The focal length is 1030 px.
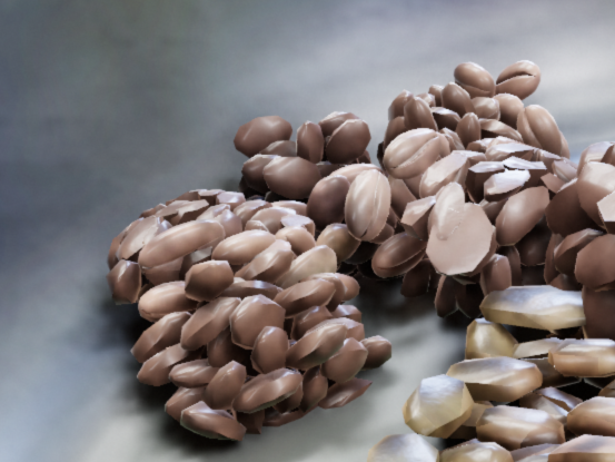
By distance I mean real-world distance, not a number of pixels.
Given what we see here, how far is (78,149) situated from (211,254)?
0.129ft

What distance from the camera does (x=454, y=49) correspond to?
0.693 feet

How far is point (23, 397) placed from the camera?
143 millimetres

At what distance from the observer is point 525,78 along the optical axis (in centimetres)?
17.8

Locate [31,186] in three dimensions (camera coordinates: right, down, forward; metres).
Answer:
(-0.043, -0.007, 0.163)

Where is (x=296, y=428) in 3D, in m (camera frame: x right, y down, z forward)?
(-0.001, 0.026, 0.137)

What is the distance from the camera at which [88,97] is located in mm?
174

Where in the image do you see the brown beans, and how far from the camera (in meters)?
(268, 330), 0.131 meters

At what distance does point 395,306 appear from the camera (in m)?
0.161

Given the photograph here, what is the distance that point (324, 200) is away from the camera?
6.12 inches

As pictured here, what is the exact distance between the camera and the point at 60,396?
0.146 meters

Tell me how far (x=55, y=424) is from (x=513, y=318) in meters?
0.063

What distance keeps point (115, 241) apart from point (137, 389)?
0.072 ft

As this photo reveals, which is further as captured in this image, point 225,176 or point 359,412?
point 225,176

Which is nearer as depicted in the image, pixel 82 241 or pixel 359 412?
pixel 359 412

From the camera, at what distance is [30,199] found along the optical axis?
16.2cm

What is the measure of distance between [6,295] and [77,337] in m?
0.012

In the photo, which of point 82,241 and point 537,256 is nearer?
point 537,256
